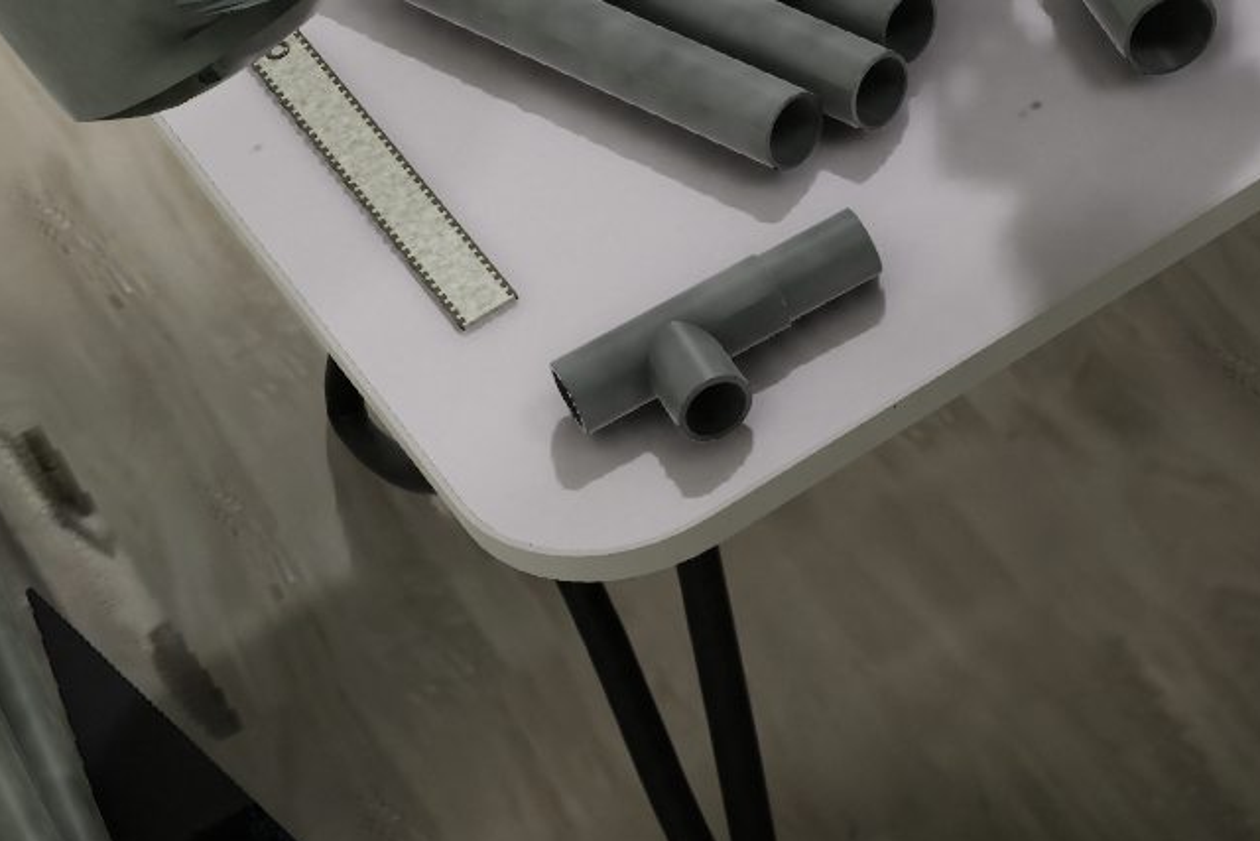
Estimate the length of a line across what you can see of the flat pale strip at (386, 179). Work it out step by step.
Physical size ≈ 2.2 cm
Edge pixels: (359, 202), (409, 162)
Apparent size = √((409 - 359)² + (202 - 162)²) = 64 px
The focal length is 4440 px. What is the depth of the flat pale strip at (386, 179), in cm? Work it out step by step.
Depth = focal length · physical size / apparent size = 4440 · 2.2 / 64 = 152.6 cm
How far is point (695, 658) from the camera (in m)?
1.476
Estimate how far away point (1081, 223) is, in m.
1.371
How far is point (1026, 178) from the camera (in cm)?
139.1
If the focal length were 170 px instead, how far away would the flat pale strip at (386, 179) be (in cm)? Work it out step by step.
Depth = focal length · physical size / apparent size = 170 · 2.2 / 64 = 5.8 cm
